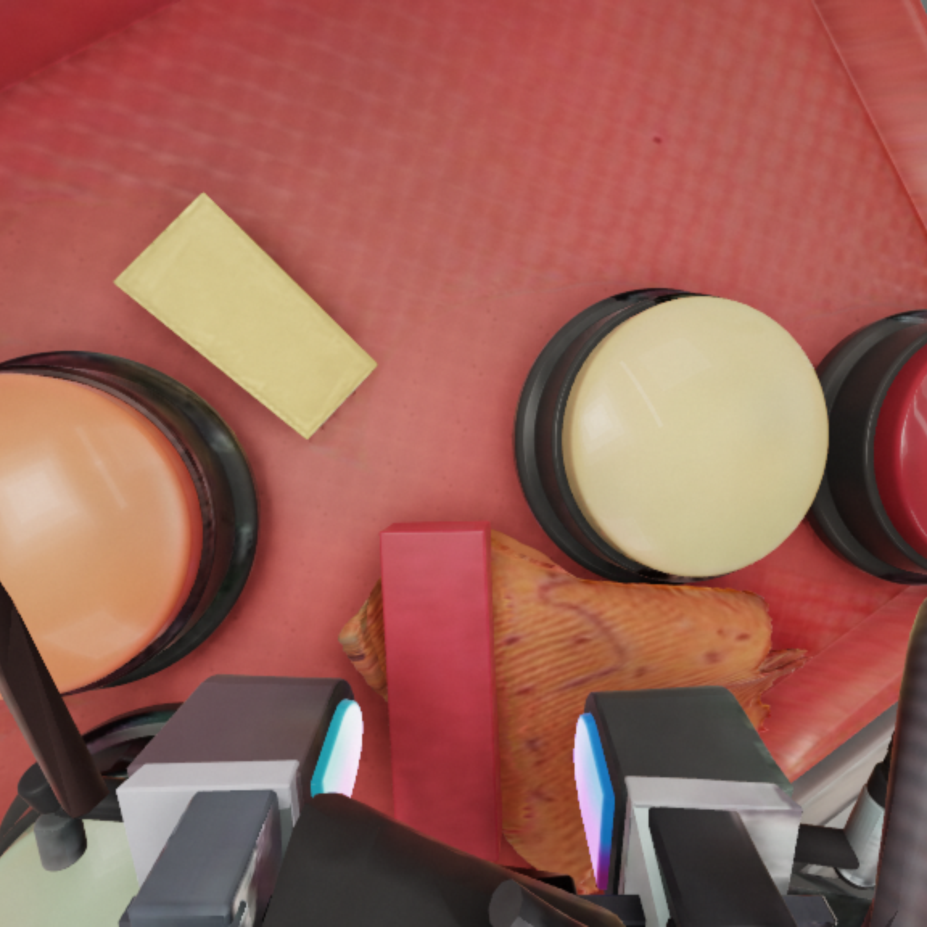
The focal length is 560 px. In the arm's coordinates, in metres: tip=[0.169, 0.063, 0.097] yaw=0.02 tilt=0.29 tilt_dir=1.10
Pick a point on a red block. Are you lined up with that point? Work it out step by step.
Red block: pixel (432, 641)
Going straight down, the gripper lands at: (454, 653)
Gap right in the image ≈ -0.006 m
Gap up in the image ≈ 0.003 m
Image right, in the arm's axes = (cos(yaw), sin(yaw)) = (cos(0.02), sin(0.02)) = (1.000, 0.020)
Image up, in the arm's axes = (-sin(yaw), cos(yaw)) = (-0.020, 1.000)
Move = gap right × image right + gap up × image up = -0.006 × (1.000, 0.020) + 0.003 × (-0.020, 1.000) = (-0.006, 0.003) m
Goal = tip + move = (0.169, 0.063) + (-0.006, 0.003) = (0.163, 0.066) m
Distance to move = √((-0.006)² + 0.003²) = 0.007 m
Lined up (within 0.02 m)? 0.007 < 0.02, so yes
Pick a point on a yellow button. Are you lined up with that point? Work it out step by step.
Yellow button: pixel (642, 427)
Going straight down, the gripper lands at: (454, 653)
Gap right in the image ≈ 0.042 m
Gap up in the image ≈ 0.060 m
Image right, in the arm's axes = (cos(yaw), sin(yaw)) = (cos(0.02), sin(0.02)) = (1.000, 0.020)
Image up, in the arm's axes = (-sin(yaw), cos(yaw)) = (-0.020, 1.000)
Move = gap right × image right + gap up × image up = 0.042 × (1.000, 0.020) + 0.060 × (-0.020, 1.000) = (0.041, 0.061) m
Goal = tip + move = (0.169, 0.063) + (0.041, 0.061) = (0.210, 0.124) m
Distance to move = √(0.041² + 0.061²) = 0.073 m
Lined up (within 0.02 m)? 0.073 ≥ 0.02, so no
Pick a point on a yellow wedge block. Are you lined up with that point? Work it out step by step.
Yellow wedge block: pixel (205, 266)
Going straight down, the gripper lands at: (454, 653)
Gap right in the image ≈ -0.060 m
Gap up in the image ≈ 0.099 m
Image right, in the arm's axes = (cos(yaw), sin(yaw)) = (cos(0.02), sin(0.02)) = (1.000, 0.020)
Image up, in the arm's axes = (-sin(yaw), cos(yaw)) = (-0.020, 1.000)
Move = gap right × image right + gap up × image up = -0.060 × (1.000, 0.020) + 0.099 × (-0.020, 1.000) = (-0.062, 0.098) m
Goal = tip + move = (0.169, 0.063) + (-0.062, 0.098) = (0.107, 0.161) m
Distance to move = √((-0.062)² + 0.098²) = 0.116 m
Lined up (within 0.02 m)? 0.116 ≥ 0.02, so no
